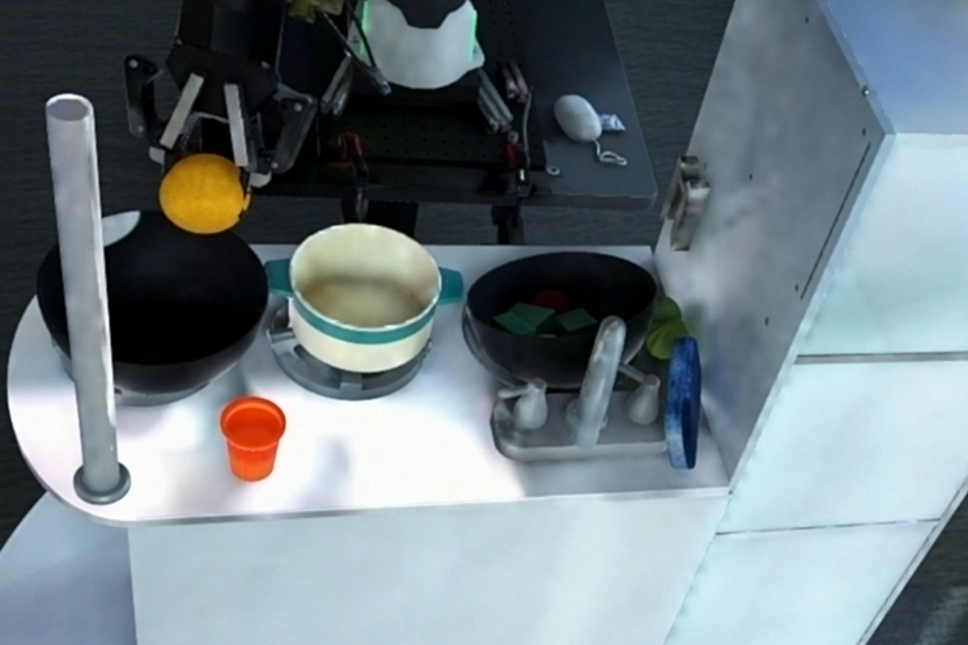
Q: Before I do anything, I need to know how wide the cream pot seen at x=385, y=296 is. In cm, please. Answer in JSON.
A: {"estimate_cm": 13.2}
Q: Does the width of the yellow ball toy seen at x=204, y=192 exceed 10cm? Answer in JSON.
A: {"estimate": false}
Q: Camera-wise, the white mouse seen at x=574, y=110 or the yellow ball toy seen at x=204, y=192, which is closer? Answer in JSON.
A: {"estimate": "yellow ball toy"}
Q: To grasp the orange container seen at x=266, y=420, what opening width is needed, in cm? Answer in JSON.
A: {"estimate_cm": 4.8}
Q: Can you estimate how far the blue slab seen at x=683, y=368 is from the orange container seen at x=266, y=420, in cm? Answer in JSON.
A: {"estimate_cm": 34.9}
Q: Measure the cream pot seen at x=385, y=296 to the white mouse seen at x=574, y=110, straight line. In cm, please. Answer in JSON.
A: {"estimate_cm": 80.5}
